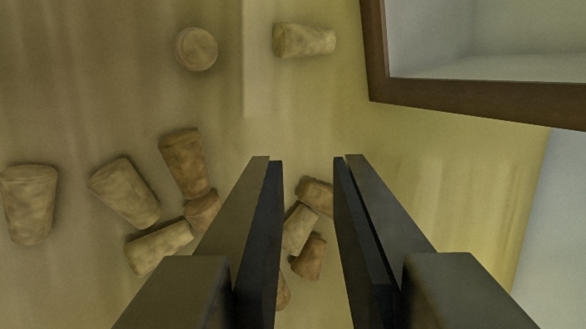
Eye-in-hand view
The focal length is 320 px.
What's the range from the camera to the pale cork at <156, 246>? Relative to the camera, the pale cork at <156, 246> sits at a depth of 182 mm.
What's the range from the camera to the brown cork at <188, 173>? Relative to the camera, the brown cork at <188, 173> sits at a depth of 172 mm.
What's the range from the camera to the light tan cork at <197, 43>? Relative to the camera, the light tan cork at <197, 43> sits at a depth of 138 mm.
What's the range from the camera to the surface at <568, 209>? Relative to the camera, the surface at <568, 209> sits at a depth of 288 mm.
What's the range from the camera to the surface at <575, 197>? Relative to the camera, the surface at <575, 197> sits at a depth of 282 mm.
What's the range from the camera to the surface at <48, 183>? Relative to the camera, the surface at <48, 183> sits at a depth of 154 mm.
